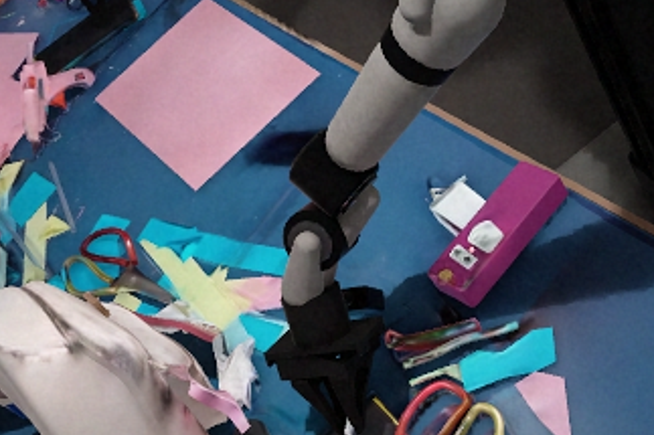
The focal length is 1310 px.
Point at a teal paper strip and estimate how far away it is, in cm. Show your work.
Position in the image: (486, 371)
Opposite edges: (461, 373), (554, 345)
Span in the image = √((554 - 461)² + (373 - 345)²) = 97 px
True span ≈ 9.1 cm
Distance from the camera = focal length · true span / span in the image = 1310 · 9.1 / 97 = 122.9 cm
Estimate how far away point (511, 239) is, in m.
1.282
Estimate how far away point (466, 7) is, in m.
0.973
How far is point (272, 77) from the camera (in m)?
1.642
